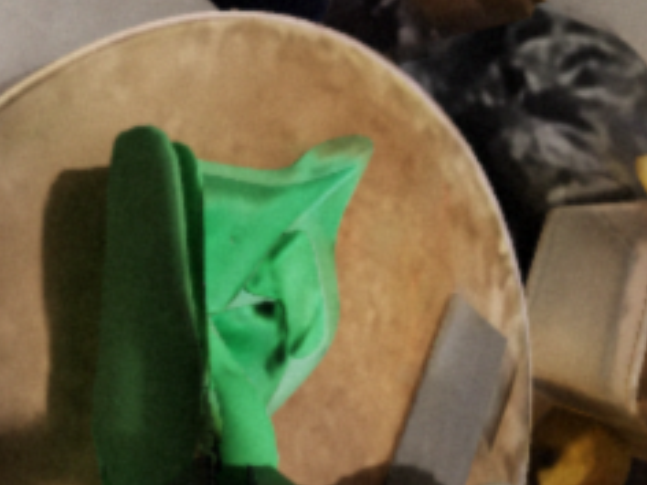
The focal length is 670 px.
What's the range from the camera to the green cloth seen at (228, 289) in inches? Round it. about 10 inches
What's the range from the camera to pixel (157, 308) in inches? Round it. about 6 inches
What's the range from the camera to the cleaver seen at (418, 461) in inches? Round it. about 15 inches
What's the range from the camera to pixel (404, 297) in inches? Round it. about 14 inches
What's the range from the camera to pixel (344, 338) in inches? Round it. about 13 inches
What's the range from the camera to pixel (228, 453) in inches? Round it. about 5 inches
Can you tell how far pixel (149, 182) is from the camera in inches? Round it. about 6 inches
